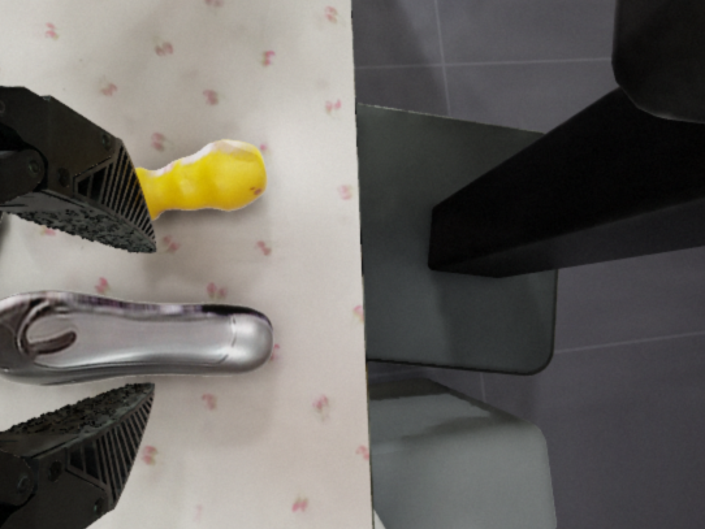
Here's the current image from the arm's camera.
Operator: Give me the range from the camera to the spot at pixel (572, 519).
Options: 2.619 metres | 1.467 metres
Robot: 1.467 metres
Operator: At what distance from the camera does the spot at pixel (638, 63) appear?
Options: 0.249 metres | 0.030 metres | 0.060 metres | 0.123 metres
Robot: 0.249 metres
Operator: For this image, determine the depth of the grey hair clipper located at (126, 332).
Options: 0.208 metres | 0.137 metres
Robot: 0.208 metres
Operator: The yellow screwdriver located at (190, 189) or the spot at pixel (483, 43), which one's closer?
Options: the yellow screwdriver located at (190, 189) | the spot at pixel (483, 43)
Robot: the yellow screwdriver located at (190, 189)
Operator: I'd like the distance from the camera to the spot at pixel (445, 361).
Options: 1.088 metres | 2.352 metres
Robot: 1.088 metres
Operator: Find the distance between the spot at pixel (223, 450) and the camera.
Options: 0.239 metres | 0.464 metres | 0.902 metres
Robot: 0.239 metres
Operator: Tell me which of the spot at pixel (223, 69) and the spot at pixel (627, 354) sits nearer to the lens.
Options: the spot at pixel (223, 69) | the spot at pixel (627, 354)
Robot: the spot at pixel (223, 69)
